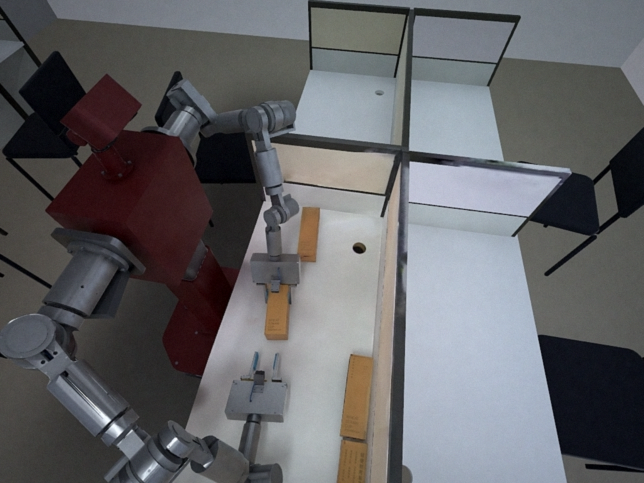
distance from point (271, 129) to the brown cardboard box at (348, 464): 860 mm
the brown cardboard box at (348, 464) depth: 794 mm
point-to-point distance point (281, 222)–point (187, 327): 879 mm
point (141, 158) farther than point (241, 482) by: 101 mm
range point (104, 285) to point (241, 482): 479 mm
